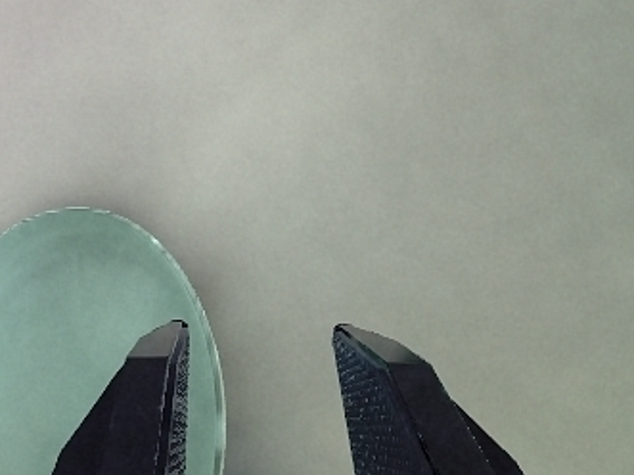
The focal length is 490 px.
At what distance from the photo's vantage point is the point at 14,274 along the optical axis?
0.743ft

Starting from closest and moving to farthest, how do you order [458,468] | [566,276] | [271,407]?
1. [458,468]
2. [566,276]
3. [271,407]

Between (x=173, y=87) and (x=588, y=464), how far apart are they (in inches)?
8.23

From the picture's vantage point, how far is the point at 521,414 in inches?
7.41

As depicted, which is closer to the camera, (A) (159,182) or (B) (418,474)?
(B) (418,474)

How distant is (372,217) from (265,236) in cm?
4.2

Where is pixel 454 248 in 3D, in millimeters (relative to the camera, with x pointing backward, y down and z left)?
(-192, 5, -46)

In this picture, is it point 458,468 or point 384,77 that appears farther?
point 384,77

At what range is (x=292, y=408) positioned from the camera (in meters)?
0.204

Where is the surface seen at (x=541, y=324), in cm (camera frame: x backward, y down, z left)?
(-18.7, 3.1, -7.2)

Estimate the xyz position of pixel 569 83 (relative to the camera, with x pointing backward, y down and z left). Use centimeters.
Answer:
(-18.5, -4.7, -7.6)

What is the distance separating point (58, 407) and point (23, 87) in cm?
15.9

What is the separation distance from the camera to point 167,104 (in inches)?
8.40

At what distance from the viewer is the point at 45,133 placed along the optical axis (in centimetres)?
22.7

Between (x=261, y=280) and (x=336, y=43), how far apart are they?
0.095m

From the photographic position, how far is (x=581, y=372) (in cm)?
18.5

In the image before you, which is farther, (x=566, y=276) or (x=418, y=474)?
(x=566, y=276)

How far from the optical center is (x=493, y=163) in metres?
0.189

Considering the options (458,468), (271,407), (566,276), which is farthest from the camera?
(271,407)

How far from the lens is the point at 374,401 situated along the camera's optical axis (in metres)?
0.077

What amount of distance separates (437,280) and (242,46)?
4.69 inches

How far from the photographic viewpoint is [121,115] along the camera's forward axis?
0.218 m

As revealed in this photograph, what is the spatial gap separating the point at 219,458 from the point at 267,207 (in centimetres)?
10.1
